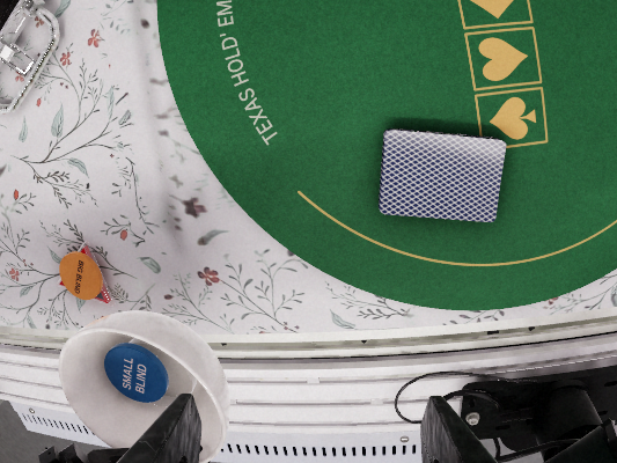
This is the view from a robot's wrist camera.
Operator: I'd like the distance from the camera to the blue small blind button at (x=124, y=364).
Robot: About 27.4 cm from the camera.
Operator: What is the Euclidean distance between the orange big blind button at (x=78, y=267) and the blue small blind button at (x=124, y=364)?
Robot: Looks like 14.4 cm.
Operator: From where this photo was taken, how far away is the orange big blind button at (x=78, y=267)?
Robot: 37.3 cm.
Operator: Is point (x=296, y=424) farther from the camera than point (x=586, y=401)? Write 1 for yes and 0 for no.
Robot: 1
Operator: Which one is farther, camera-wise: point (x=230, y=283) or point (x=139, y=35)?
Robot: I'd go with point (x=230, y=283).
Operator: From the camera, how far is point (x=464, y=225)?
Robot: Estimated at 32.6 cm.
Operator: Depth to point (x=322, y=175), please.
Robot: Point (x=322, y=175) sits about 32.7 cm away.
